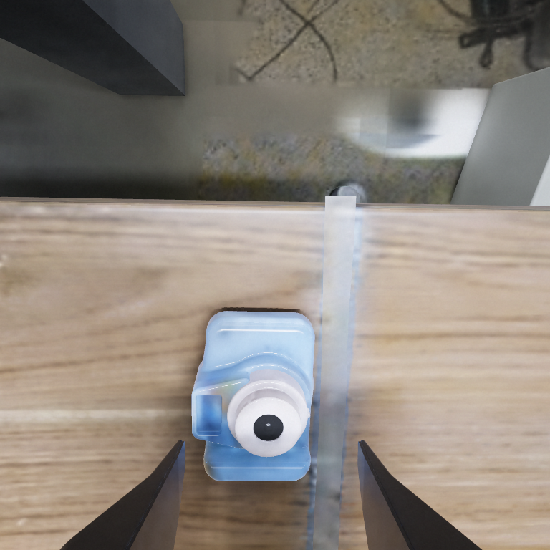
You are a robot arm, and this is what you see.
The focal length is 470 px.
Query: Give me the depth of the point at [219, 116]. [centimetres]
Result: 104.7 centimetres
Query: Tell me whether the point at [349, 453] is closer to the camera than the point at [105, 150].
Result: Yes
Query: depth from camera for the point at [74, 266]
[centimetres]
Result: 23.2 centimetres
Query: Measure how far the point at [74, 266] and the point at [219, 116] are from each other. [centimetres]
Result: 88.6 centimetres
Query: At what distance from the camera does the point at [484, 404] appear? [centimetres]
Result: 26.0 centimetres
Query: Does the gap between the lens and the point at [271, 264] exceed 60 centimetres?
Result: No
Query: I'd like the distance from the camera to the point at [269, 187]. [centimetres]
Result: 108.9 centimetres
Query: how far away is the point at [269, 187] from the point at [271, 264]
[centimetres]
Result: 87.5 centimetres
